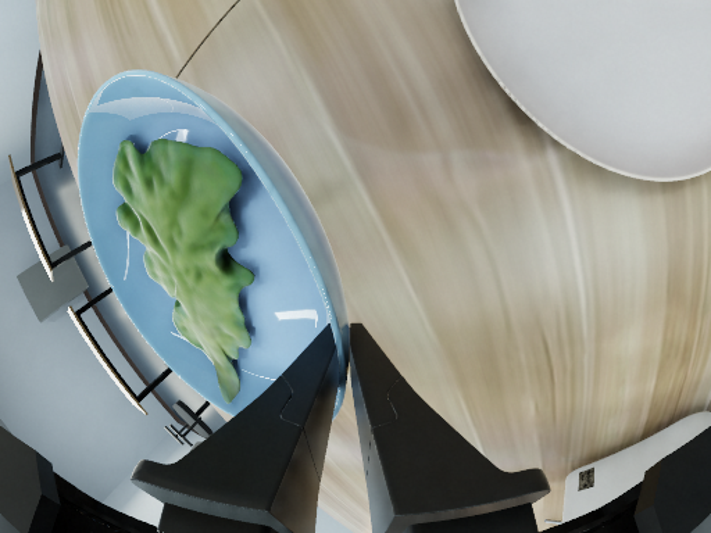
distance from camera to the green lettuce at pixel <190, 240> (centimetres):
13.0
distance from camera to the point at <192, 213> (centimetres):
12.1
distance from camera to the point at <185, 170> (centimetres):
11.5
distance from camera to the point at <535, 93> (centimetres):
14.2
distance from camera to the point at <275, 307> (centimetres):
14.3
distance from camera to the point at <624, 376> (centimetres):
20.1
